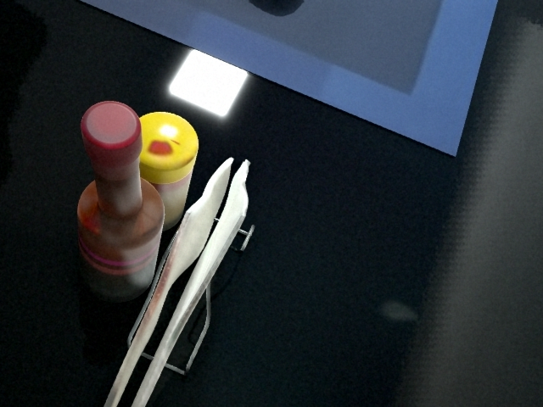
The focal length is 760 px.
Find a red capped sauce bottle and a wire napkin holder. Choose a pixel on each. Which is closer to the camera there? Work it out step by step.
Red capped sauce bottle: pixel (109, 246), depth ≈ 39.9 cm
Wire napkin holder: pixel (142, 310), depth ≈ 44.7 cm
Comparison: 39.9 < 44.7
Closer: red capped sauce bottle
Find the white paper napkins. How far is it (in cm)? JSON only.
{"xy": [229, 216], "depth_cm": 44.0}
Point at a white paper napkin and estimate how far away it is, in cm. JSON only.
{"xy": [192, 241], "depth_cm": 44.9}
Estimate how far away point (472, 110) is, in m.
0.602
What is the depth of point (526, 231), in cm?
55.3
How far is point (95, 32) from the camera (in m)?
0.571
